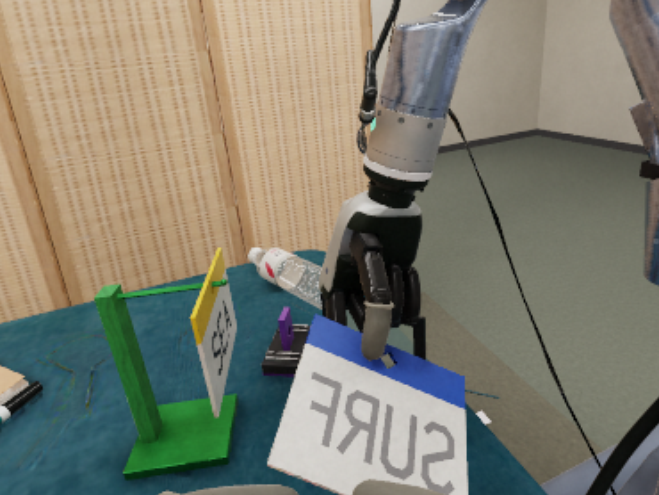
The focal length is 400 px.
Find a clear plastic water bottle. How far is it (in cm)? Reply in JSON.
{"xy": [303, 276], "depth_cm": 66.0}
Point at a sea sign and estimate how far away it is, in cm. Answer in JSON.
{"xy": [218, 344], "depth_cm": 39.3}
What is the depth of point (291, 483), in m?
0.395
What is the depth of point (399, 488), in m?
0.118
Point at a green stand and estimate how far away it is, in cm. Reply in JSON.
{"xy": [196, 437], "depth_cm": 43.9}
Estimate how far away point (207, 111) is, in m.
1.121
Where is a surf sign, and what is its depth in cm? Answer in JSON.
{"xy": [382, 424], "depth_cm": 27.5}
